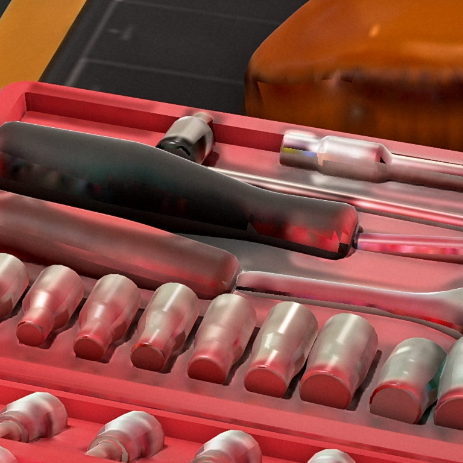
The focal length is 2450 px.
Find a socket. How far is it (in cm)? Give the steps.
Pixel: (345, 339)
Edge pixels: (311, 349), (366, 373)
Apparent size = √((366 - 311)² + (373 - 349)²) = 60 px
Actual size ≈ 1.3 cm
Depth = focal length × actual size / apparent size = 2450 × 1.3 / 60 = 53.1 cm
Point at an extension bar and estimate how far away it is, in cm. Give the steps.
Pixel: (326, 155)
Edge pixels: (369, 182), (375, 142)
Apparent size = √((375 - 369)² + (182 - 142)²) = 40 px
Actual size ≈ 1.0 cm
Depth = focal length × actual size / apparent size = 2450 × 1.0 / 40 = 61.2 cm
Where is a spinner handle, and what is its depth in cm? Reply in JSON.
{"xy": [75, 157], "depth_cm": 60.6}
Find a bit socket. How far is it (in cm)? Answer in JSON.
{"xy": [23, 416], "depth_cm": 50.1}
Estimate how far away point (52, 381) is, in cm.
54.1
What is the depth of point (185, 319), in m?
0.561
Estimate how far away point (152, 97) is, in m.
0.700
